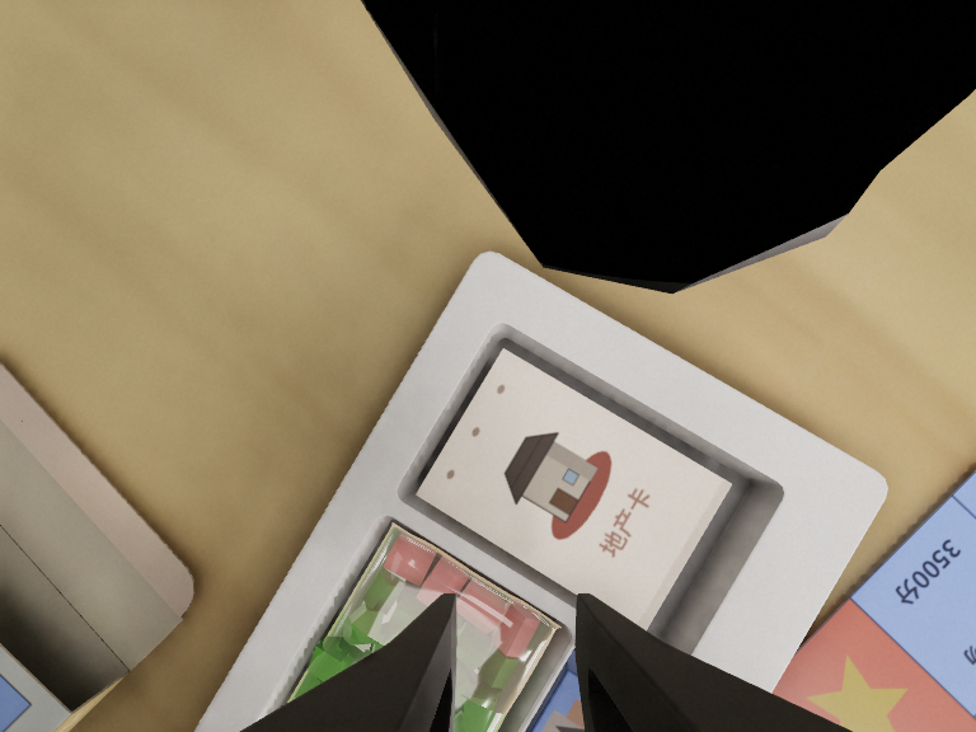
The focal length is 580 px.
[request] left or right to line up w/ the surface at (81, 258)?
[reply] Left.
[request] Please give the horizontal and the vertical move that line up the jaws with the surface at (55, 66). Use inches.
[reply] Left: 5 in; up: 5 in.
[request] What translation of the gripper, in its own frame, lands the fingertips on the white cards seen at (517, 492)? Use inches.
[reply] Right: 0 in; up: 1 in; forward: 1 in.
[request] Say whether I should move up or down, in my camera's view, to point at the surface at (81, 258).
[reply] Up.
